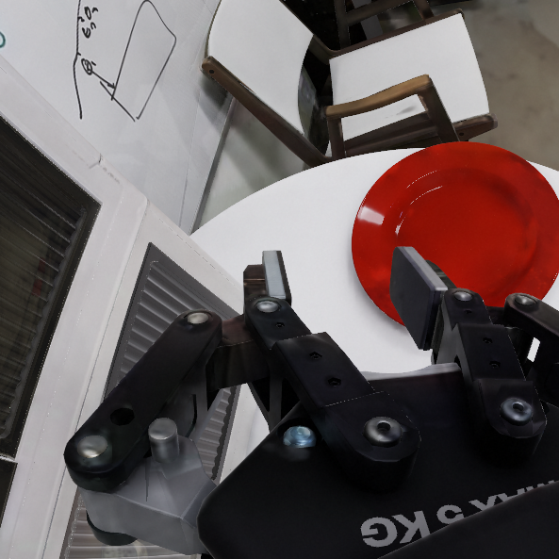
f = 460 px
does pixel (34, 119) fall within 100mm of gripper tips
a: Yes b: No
b
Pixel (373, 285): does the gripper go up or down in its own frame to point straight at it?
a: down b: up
a
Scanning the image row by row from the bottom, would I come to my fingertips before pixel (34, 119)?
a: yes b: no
a
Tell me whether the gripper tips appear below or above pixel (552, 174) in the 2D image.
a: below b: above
a
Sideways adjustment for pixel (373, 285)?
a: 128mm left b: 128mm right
b
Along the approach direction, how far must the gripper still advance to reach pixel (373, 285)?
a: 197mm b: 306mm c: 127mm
b
